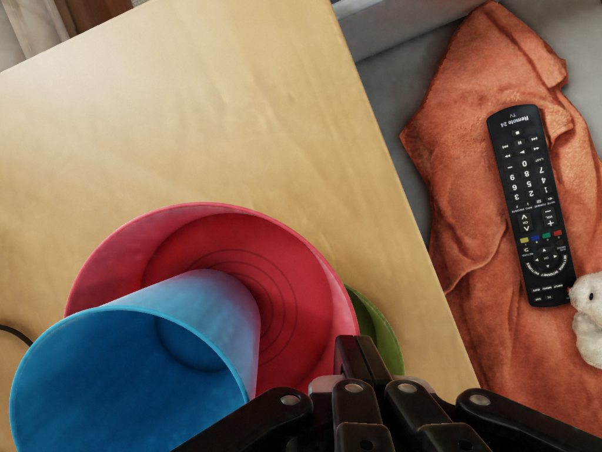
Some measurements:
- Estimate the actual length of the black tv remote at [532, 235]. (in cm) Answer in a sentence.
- Measured along its longest side, the black tv remote at [532, 235] is about 21.6 centimeters.
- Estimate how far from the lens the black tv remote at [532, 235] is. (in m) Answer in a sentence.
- The depth of the black tv remote at [532, 235] is 0.448 meters.
